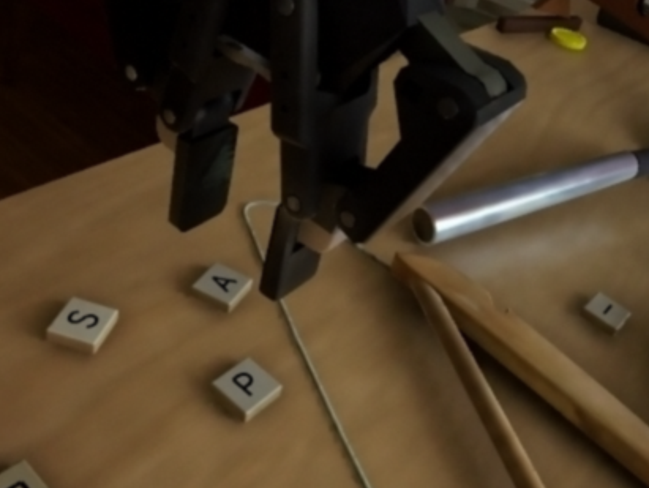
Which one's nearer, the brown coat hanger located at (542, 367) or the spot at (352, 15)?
spot at (352, 15)
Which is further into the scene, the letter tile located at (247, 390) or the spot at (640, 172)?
spot at (640, 172)
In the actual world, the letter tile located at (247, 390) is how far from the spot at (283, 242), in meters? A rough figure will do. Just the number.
0.08
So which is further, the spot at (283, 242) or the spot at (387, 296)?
spot at (387, 296)
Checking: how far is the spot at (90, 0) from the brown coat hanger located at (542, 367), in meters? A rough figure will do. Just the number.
1.31
